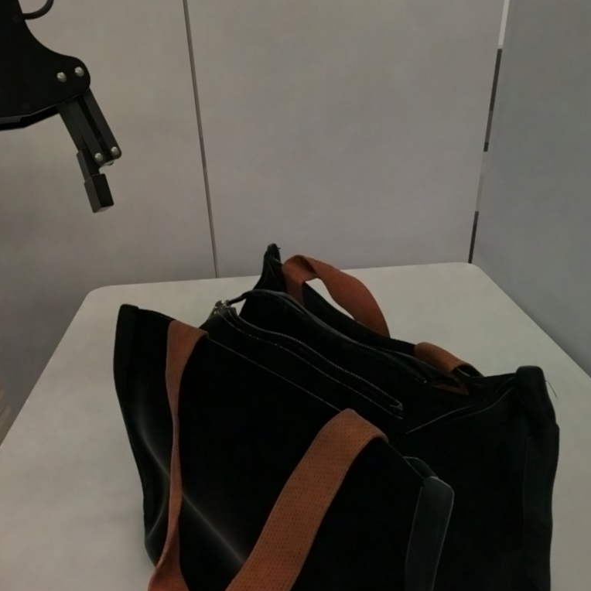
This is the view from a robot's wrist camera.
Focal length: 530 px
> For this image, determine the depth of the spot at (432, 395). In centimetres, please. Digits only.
27.9
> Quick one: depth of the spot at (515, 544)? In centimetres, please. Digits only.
28.4
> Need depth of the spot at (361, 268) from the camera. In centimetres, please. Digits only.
82.6
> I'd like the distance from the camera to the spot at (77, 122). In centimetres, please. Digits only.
28.9
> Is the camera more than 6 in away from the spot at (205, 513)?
yes
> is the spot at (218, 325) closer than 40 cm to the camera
yes
